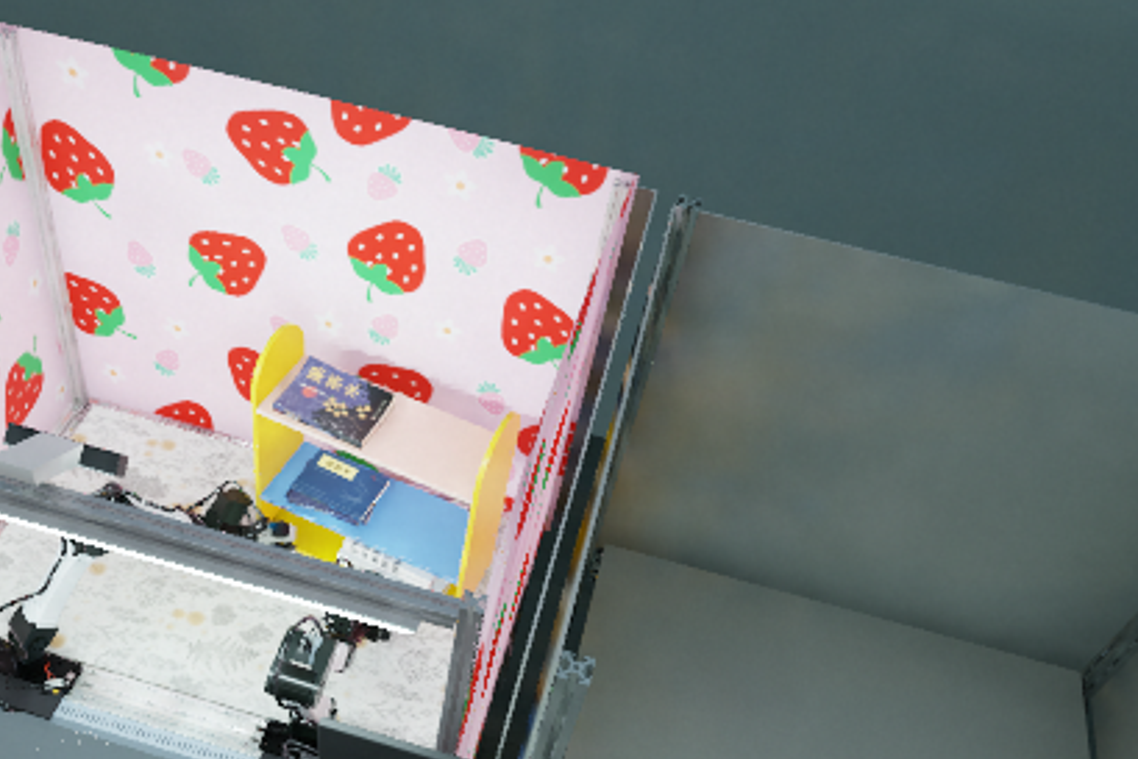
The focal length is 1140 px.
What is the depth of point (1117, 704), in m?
2.509
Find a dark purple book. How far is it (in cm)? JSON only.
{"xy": [329, 407], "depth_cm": 229.8}
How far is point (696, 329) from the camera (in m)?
2.231
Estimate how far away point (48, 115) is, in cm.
229.7
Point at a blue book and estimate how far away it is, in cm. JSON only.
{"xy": [357, 499], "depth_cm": 249.5}
